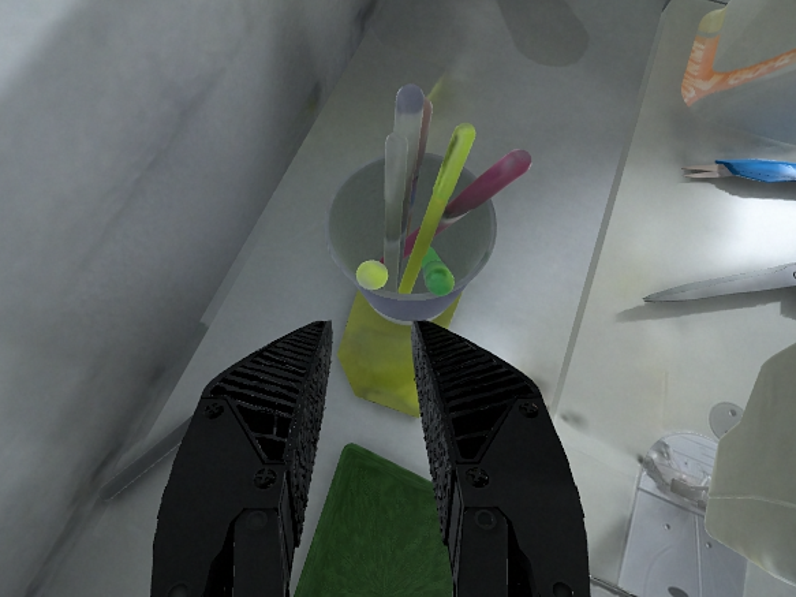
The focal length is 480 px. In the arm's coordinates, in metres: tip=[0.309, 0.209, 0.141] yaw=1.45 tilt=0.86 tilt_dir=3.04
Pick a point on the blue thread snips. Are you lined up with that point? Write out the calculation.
Blue thread snips: pixel (761, 174)
Spot straight below the gripper: (377, 386)
Offset right in the image ≈ 0.276 m
Offset up in the image ≈ 0.145 m
Image right, in the arm's axes = (cos(yaw), sin(yaw)) = (cos(1.45), sin(1.45)) = (0.121, 0.993)
Image up, in the arm's axes = (-sin(yaw), cos(yaw)) = (-0.993, 0.121)
Move = offset right × image right + offset up × image up = 0.276 × (0.121, 0.993) + 0.145 × (-0.993, 0.121) = (-0.111, 0.292) m
New position = tip + move = (0.309, 0.209) + (-0.111, 0.292) = (0.198, 0.501) m
Length of the move = √((-0.111)² + 0.292²) = 0.312 m
Lined up (within 0.02 m)? 0.312 ≥ 0.02, so no
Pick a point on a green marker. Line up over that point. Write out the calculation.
Green marker: pixel (434, 276)
Spot straight below the gripper: (377, 386)
Offset right in the image ≈ 0.028 m
Offset up in the image ≈ 0.034 m
Image right, in the arm's axes = (cos(yaw), sin(yaw)) = (cos(1.45), sin(1.45)) = (0.121, 0.993)
Image up, in the arm's axes = (-sin(yaw), cos(yaw)) = (-0.993, 0.121)
Move = offset right × image right + offset up × image up = 0.028 × (0.121, 0.993) + 0.034 × (-0.993, 0.121) = (-0.030, 0.032) m
New position = tip + move = (0.309, 0.209) + (-0.030, 0.032) = (0.279, 0.241) m
Length of the move = √((-0.030)² + 0.032²) = 0.044 m
Lined up to begin with (within 0.02 m)? 0.044 ≥ 0.02, so no
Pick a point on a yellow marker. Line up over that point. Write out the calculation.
Yellow marker: pixel (443, 194)
Spot straight below the gripper: (377, 386)
Offset right in the image ≈ 0.035 m
Offset up in the image ≈ 0.078 m
Image right, in the arm's axes = (cos(yaw), sin(yaw)) = (cos(1.45), sin(1.45)) = (0.121, 0.993)
Image up, in the arm's axes = (-sin(yaw), cos(yaw)) = (-0.993, 0.121)
Move = offset right × image right + offset up × image up = 0.035 × (0.121, 0.993) + 0.078 × (-0.993, 0.121) = (-0.073, 0.044) m
New position = tip + move = (0.309, 0.209) + (-0.073, 0.044) = (0.236, 0.253) m
Length of the move = √((-0.073)² + 0.044²) = 0.085 m
Lined up to begin with (within 0.02 m)? 0.085 ≥ 0.02, so no
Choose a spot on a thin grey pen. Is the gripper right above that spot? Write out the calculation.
Thin grey pen: pixel (144, 465)
Spot straight below the gripper: (377, 386)
Offset right in the image ≈ -0.139 m
Offset up in the image ≈ -0.046 m
Image right, in the arm's axes = (cos(yaw), sin(yaw)) = (cos(1.45), sin(1.45)) = (0.121, 0.993)
Image up, in the arm's axes = (-sin(yaw), cos(yaw)) = (-0.993, 0.121)
Move = offset right × image right + offset up × image up = -0.139 × (0.121, 0.993) + (-0.046) × (-0.993, 0.121) = (0.029, -0.144) m
New position = tip + move = (0.309, 0.209) + (0.029, -0.144) = (0.338, 0.065) m
Length of the move = √(0.029² + (-0.144)²) = 0.147 m
Lined up (within 0.02 m)? 0.147 ≥ 0.02, so no
